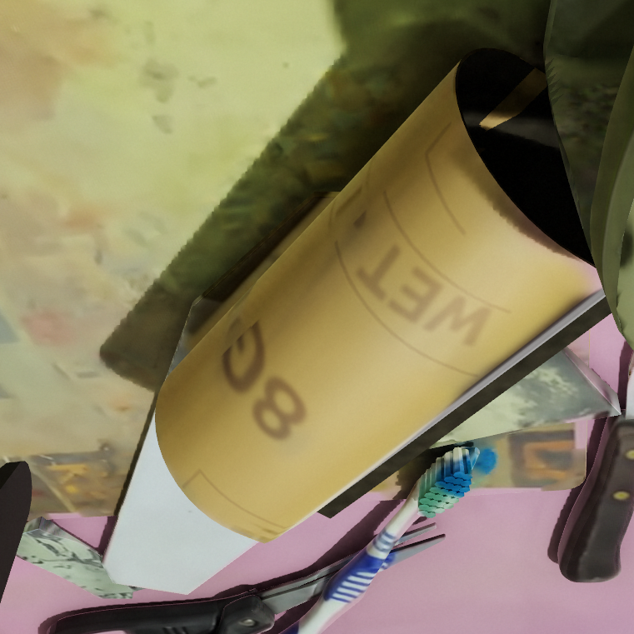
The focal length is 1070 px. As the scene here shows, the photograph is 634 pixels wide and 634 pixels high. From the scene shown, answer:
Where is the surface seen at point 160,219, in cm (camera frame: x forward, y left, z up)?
(28.4, 4.1, 2.6)

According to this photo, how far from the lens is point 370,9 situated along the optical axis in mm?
233

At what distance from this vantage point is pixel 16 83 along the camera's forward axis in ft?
0.828

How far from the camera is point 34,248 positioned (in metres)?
0.294

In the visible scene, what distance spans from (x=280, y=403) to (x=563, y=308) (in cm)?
7.4

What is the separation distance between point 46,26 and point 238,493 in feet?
0.406

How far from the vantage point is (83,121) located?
0.853 ft

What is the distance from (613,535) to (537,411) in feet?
0.248

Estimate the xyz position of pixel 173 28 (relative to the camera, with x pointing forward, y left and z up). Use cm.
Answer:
(23.9, 3.2, 6.5)

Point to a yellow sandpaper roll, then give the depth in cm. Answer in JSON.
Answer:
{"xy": [433, 326], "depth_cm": 22.6}

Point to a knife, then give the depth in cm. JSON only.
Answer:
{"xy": [621, 436], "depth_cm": 33.8}

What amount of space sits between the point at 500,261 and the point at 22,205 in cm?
13.5

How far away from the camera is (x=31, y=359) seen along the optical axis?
330 mm

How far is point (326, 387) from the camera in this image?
247 mm

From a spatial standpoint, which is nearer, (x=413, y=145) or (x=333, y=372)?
(x=413, y=145)

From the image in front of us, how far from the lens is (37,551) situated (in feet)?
1.369

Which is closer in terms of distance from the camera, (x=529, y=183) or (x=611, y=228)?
(x=611, y=228)

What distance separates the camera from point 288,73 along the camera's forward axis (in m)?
0.247

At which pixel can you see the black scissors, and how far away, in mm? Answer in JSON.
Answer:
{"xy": [182, 631], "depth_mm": 450}

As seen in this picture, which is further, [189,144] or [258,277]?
[258,277]
